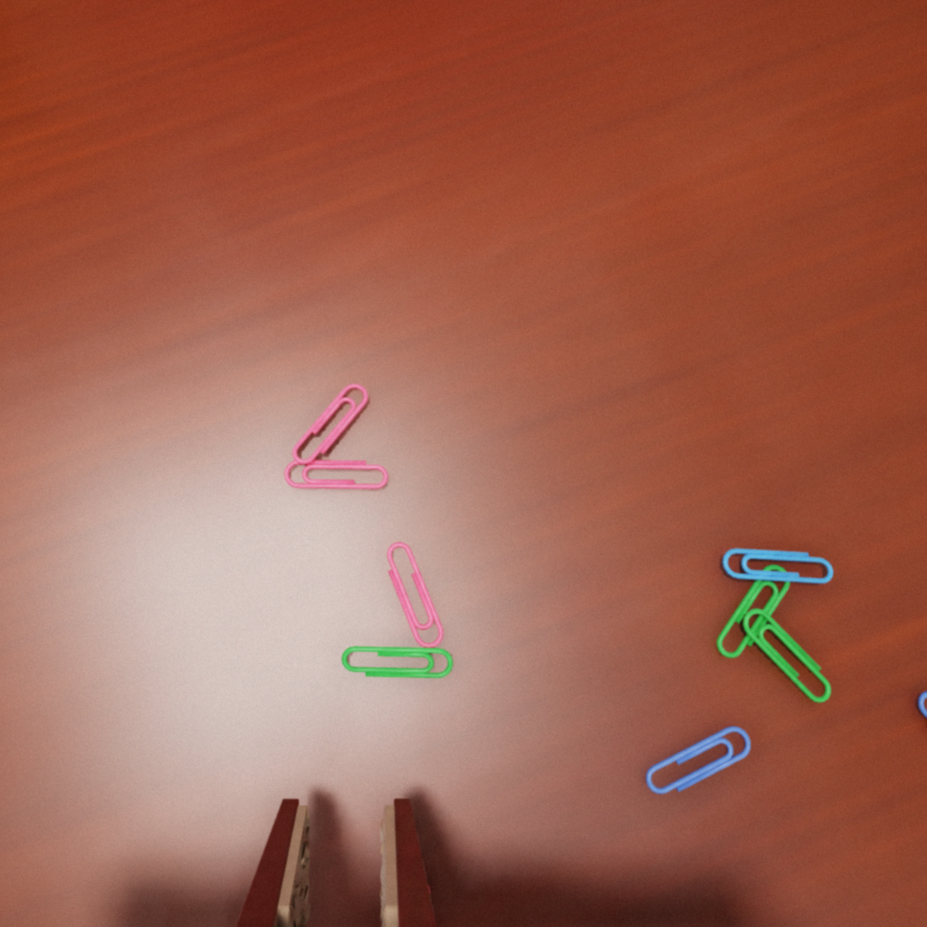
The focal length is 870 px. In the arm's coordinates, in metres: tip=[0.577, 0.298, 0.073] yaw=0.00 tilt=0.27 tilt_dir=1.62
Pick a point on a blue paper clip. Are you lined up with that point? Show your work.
Blue paper clip: pixel (679, 756)
Spot straight below the gripper: (351, 832)
Gap right in the picture ≈ 0.081 m
Gap up in the picture ≈ 0.017 m
Picture right, in the arm's axes = (cos(yaw), sin(yaw)) = (cos(0.00), sin(0.00)) = (1.000, 0.000)
Picture up, in the arm's axes = (-sin(yaw), cos(yaw)) = (0.000, 1.000)
Move = gap right × picture right + gap up × picture up = 0.081 × (1.000, 0.000) + 0.017 × (0.000, 1.000) = (0.081, 0.017) m
New position = tip + move = (0.577, 0.298) + (0.081, 0.017) = (0.658, 0.315) m
Length of the move = √(0.081² + 0.017²) = 0.083 m
Lined up (within 0.02 m)? 0.083 ≥ 0.02, so no
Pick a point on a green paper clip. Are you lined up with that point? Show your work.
Green paper clip: pixel (409, 650)
Spot straight below the gripper: (351, 832)
Gap right in the picture ≈ 0.015 m
Gap up in the picture ≈ 0.042 m
Picture right, in the arm's axes = (cos(yaw), sin(yaw)) = (cos(0.00), sin(0.00)) = (1.000, 0.000)
Picture up, in the arm's axes = (-sin(yaw), cos(yaw)) = (0.000, 1.000)
Move = gap right × picture right + gap up × picture up = 0.015 × (1.000, 0.000) + 0.042 × (0.000, 1.000) = (0.015, 0.042) m
New position = tip + move = (0.577, 0.298) + (0.015, 0.042) = (0.592, 0.340) m
Length of the move = √(0.015² + 0.042²) = 0.045 m
Lined up (within 0.02 m)? 0.045 ≥ 0.02, so no
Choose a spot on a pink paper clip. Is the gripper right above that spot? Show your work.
Pink paper clip: pixel (328, 411)
Spot straight below the gripper: (351, 832)
Gap right in the picture ≈ -0.007 m
Gap up in the picture ≈ 0.104 m
Picture right, in the arm's axes = (cos(yaw), sin(yaw)) = (cos(0.00), sin(0.00)) = (1.000, 0.000)
Picture up, in the arm's axes = (-sin(yaw), cos(yaw)) = (0.000, 1.000)
Move = gap right × picture right + gap up × picture up = -0.007 × (1.000, 0.000) + 0.104 × (0.000, 1.000) = (-0.007, 0.104) m
New position = tip + move = (0.577, 0.298) + (-0.007, 0.104) = (0.570, 0.402) m
Length of the move = √((-0.007)² + 0.104²) = 0.104 m
Lined up (within 0.02 m)? 0.104 ≥ 0.02, so no
